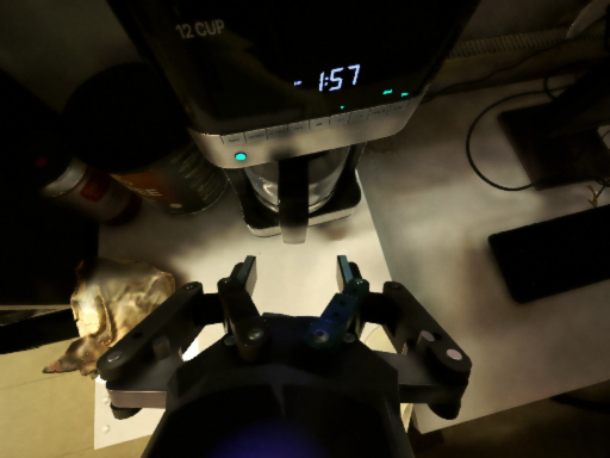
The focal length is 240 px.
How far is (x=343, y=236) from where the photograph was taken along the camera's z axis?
43.7cm

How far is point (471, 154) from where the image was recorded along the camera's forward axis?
652 millimetres

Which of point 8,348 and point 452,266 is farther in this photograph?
point 8,348

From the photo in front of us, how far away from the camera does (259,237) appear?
1.416ft

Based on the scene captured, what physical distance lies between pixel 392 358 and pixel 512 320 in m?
0.620

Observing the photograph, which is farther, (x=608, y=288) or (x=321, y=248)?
(x=608, y=288)

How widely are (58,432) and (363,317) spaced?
1603 millimetres

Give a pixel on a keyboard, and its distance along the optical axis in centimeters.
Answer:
(568, 239), 56.3 centimeters

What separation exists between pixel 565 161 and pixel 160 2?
2.996ft

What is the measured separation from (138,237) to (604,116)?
33.02 inches

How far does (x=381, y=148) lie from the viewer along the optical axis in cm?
64.5

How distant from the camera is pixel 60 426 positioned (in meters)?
1.031

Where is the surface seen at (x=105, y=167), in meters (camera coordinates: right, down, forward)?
(-0.231, -0.071, 0.283)

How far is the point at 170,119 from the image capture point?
1.009 ft

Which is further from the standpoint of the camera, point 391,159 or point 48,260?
point 391,159

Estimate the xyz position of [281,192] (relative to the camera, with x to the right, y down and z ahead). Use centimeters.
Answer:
(-2.3, -3.6, 24.2)

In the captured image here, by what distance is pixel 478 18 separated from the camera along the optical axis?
0.529 metres

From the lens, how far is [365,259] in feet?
1.398
